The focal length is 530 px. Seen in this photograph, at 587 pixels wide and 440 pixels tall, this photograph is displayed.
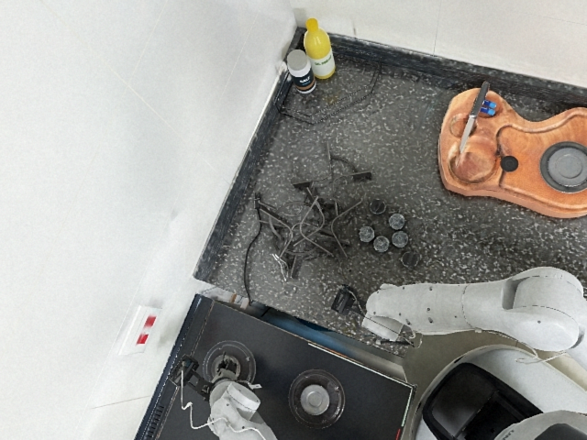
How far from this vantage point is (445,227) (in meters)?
1.41

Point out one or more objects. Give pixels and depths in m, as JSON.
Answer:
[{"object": "wooden cutting board", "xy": [534, 139], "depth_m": 1.364}, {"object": "yellow bottle", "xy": [315, 38], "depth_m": 1.376}, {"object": "large burner ring", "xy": [549, 182], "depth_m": 1.332}, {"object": "salt jar", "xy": [304, 75], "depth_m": 1.461}, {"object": "pan support", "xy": [273, 216], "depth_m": 1.365}]

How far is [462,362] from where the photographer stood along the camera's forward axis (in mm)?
1895

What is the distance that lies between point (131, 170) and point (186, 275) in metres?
0.47

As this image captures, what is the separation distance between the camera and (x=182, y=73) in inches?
41.19

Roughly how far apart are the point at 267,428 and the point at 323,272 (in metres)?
0.47

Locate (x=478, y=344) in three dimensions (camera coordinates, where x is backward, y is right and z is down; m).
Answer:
(-2.174, 0.753, 0.507)

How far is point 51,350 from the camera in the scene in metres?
0.96

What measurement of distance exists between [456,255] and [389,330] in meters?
0.43

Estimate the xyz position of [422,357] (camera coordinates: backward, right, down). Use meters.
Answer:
(-2.203, 0.532, 0.566)

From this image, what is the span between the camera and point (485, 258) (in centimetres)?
137.4

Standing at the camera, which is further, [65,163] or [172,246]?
[172,246]

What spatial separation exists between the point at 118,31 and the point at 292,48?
0.77 m

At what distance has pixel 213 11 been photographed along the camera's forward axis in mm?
1075

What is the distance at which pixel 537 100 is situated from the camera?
1.44 m

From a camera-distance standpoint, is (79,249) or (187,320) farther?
(187,320)

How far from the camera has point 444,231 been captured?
140.8 centimetres

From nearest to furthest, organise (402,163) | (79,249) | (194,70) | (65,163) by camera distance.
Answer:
(65,163) < (79,249) < (194,70) < (402,163)
